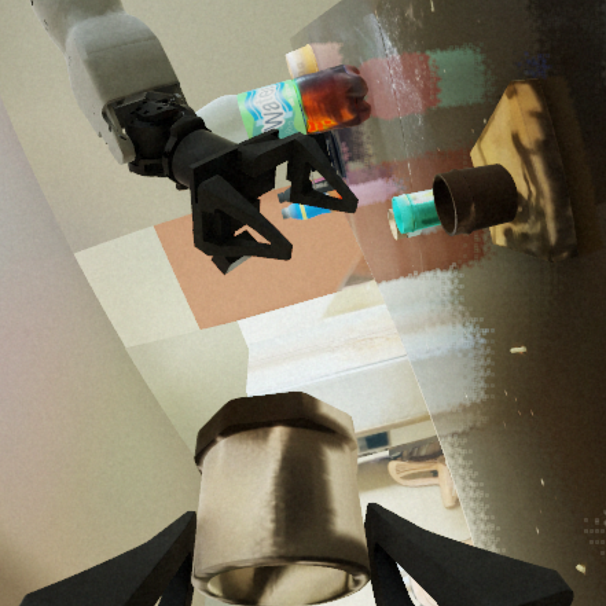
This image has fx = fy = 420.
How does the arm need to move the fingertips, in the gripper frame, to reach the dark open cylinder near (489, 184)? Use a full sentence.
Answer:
The hand-frame displacement from the fingertips to the dark open cylinder near (489, 184) is 10.1 cm right, 12.0 cm up and 6.8 cm forward.
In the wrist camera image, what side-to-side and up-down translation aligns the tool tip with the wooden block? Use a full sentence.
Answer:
In the wrist camera view, aligning the jaws with the wooden block takes a move of 11.3 cm right and 12.5 cm up.
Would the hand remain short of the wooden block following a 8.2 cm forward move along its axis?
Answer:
no
